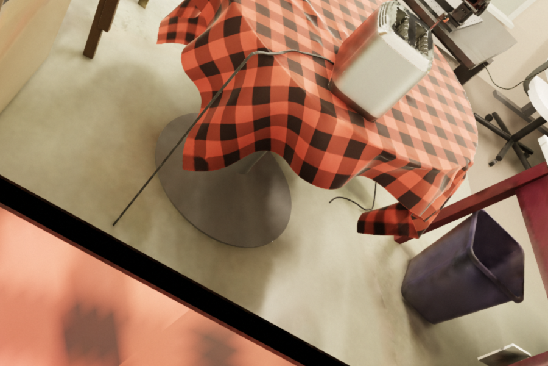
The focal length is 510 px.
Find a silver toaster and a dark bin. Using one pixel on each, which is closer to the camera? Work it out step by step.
Silver toaster: pixel (388, 39), depth ≈ 105.6 cm
Dark bin: pixel (436, 277), depth ≈ 190.8 cm
Comparison: 105.6 < 190.8
Closer: silver toaster
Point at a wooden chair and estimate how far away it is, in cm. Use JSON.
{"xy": [93, 39], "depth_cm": 183.0}
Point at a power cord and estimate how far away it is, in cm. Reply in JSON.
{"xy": [228, 82], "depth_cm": 111.5}
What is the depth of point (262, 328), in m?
1.516
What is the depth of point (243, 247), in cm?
174.1
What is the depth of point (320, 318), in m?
1.747
